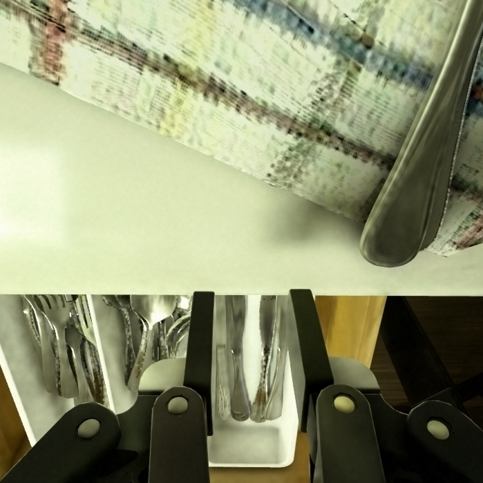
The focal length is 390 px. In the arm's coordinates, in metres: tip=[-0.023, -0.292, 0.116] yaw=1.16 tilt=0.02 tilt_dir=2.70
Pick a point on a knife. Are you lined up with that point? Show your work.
Knife: pixel (425, 153)
Going straight down, the gripper lands at: (247, 257)
Offset right in the picture ≈ 0.060 m
Offset up in the picture ≈ 0.050 m
Picture right, in the arm's axes = (cos(yaw), sin(yaw)) = (cos(1.16), sin(1.16)) = (0.399, 0.917)
Picture up, in the arm's axes = (-sin(yaw), cos(yaw)) = (-0.917, 0.399)
Move = offset right * picture right + offset up * picture up = 0.060 * (0.399, 0.917) + 0.050 * (-0.917, 0.399) = (-0.022, 0.075) m
Target = tip + move = (-0.023, -0.292) + (-0.022, 0.075) = (-0.045, -0.217) m
Length of the move = sqrt((-0.022)^2 + 0.075^2) = 0.078 m
Lined up (within 0.02 m)? 0.078 >= 0.02, so no
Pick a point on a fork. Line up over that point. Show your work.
Fork: pixel (88, 336)
Going straight down, the gripper lands at: (247, 257)
Offset right in the picture ≈ -0.147 m
Offset up in the picture ≈ -0.189 m
Picture right, in the arm's axes = (cos(yaw), sin(yaw)) = (cos(1.16), sin(1.16)) = (0.399, 0.917)
Picture up, in the arm's axes = (-sin(yaw), cos(yaw)) = (-0.917, 0.399)
Move = offset right * picture right + offset up * picture up = -0.147 * (0.399, 0.917) + (-0.189) * (-0.917, 0.399) = (0.115, -0.210) m
Target = tip + move = (-0.023, -0.292) + (0.115, -0.210) = (0.092, -0.502) m
Length of the move = sqrt(0.115^2 + (-0.210)^2) = 0.239 m
Lined up before the move (within 0.02 m)? 0.239 >= 0.02, so no
